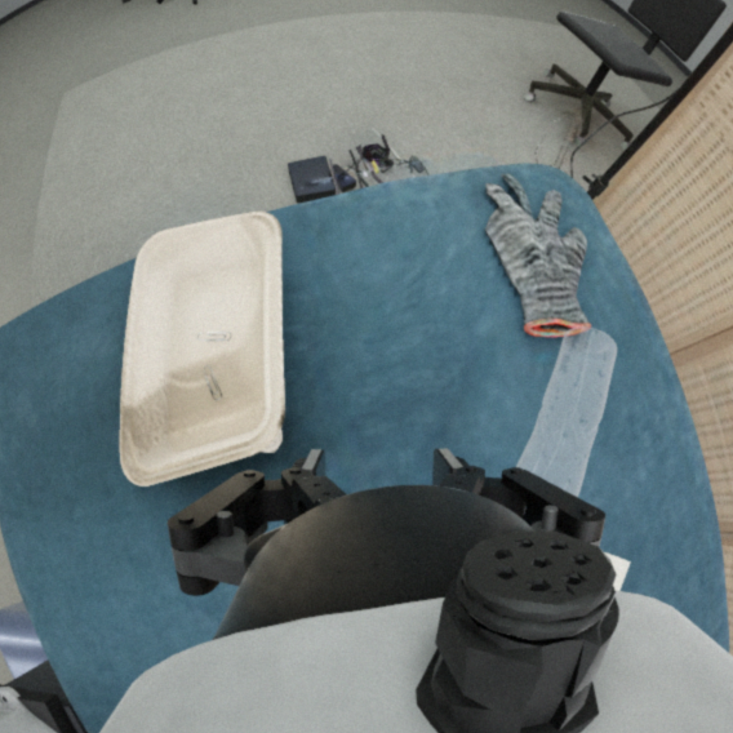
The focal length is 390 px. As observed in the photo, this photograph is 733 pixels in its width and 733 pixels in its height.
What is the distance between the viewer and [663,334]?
0.80 meters

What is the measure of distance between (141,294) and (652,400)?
0.48 meters

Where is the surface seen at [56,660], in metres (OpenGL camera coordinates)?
(-0.293, -0.283, -0.211)

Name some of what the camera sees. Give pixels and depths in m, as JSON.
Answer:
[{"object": "beige container", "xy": [210, 285], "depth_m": 0.313}, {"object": "grey glove", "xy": [543, 301], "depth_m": 0.328}, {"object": "office chair", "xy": [645, 69], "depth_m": 1.009}]

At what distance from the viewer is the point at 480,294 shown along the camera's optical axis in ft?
1.10

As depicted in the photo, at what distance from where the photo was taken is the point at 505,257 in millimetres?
341

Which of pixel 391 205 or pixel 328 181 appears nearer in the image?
pixel 391 205

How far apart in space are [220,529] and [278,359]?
0.16 metres

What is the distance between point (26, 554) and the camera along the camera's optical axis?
0.772 feet

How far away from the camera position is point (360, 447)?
294 mm

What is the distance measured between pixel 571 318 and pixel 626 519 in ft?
0.66

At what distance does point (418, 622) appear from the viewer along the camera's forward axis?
0.03 meters

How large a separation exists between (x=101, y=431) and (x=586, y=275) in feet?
1.59

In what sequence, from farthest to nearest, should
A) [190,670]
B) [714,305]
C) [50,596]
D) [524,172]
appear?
[714,305] → [524,172] → [50,596] → [190,670]

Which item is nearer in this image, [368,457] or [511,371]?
[368,457]

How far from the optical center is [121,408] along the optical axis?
0.781 feet

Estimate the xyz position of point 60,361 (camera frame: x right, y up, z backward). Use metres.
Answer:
(-0.284, 0.002, -0.284)

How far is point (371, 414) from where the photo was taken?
0.987 ft
